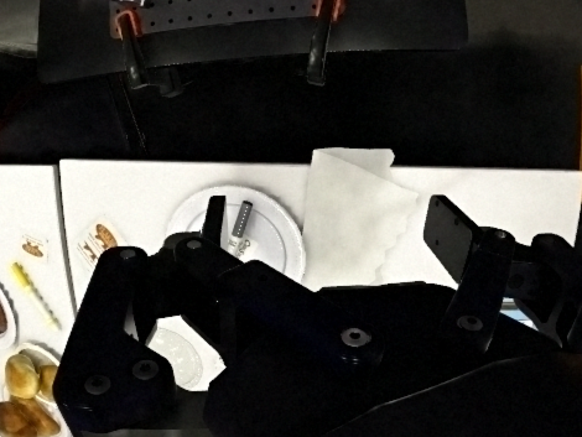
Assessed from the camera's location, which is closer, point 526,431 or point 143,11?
point 526,431

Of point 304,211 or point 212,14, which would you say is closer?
point 212,14

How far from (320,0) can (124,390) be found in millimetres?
439

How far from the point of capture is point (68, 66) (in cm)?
46.3

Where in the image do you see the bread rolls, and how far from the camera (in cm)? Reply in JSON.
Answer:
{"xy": [15, 374], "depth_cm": 54.5}

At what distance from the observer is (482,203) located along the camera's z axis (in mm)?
476

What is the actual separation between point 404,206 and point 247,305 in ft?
1.386

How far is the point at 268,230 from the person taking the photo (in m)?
0.506

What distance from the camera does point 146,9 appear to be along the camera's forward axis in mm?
425

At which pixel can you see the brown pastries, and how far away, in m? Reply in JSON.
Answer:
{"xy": [15, 435], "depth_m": 0.576}

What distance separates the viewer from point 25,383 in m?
0.550

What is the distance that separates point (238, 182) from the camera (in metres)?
0.494

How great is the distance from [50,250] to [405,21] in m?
0.611

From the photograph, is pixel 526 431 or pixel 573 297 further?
pixel 573 297

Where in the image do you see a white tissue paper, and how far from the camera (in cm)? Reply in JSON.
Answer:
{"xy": [346, 194], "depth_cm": 48.4}

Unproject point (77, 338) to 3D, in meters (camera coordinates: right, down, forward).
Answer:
(-0.044, 0.027, 0.072)

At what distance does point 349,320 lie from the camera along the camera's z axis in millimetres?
79

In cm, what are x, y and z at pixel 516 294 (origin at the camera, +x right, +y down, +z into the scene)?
(7.9, 2.8, 12.3)

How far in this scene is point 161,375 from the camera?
6.8 centimetres
